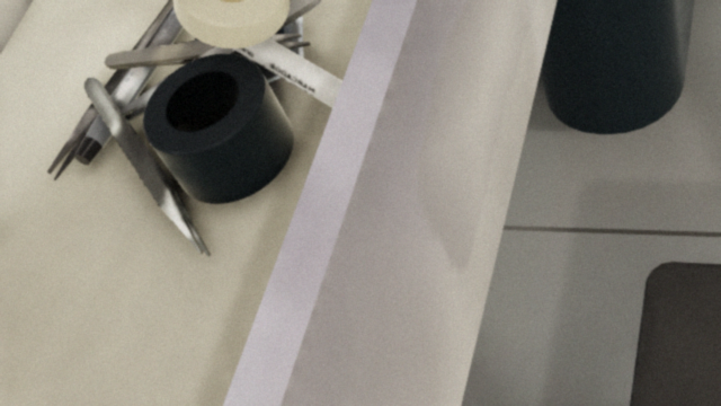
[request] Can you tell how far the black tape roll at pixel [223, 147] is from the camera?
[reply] About 40.2 centimeters.
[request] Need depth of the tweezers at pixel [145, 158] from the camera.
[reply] About 44.1 centimeters.
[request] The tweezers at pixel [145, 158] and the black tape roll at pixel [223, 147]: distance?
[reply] About 5.5 centimeters.
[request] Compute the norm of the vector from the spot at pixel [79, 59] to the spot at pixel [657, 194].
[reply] About 101.5 centimeters.
